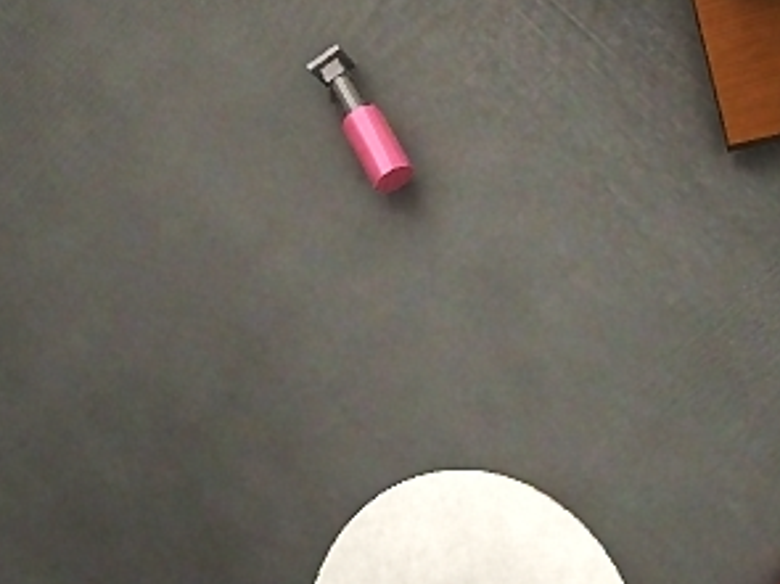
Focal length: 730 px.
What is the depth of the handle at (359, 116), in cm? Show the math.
Physical span: about 5.7 cm
Edges: (324, 53), (399, 187)
Span in pixels = sqrt((399 - 324)^2 + (187 - 53)^2) = 154 px
Distance = focal length * physical span / span in pixels = 730 * 5.7 / 154 = 27.0 cm
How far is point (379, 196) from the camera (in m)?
0.262
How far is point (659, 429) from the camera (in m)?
0.214
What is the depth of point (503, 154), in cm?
25.0
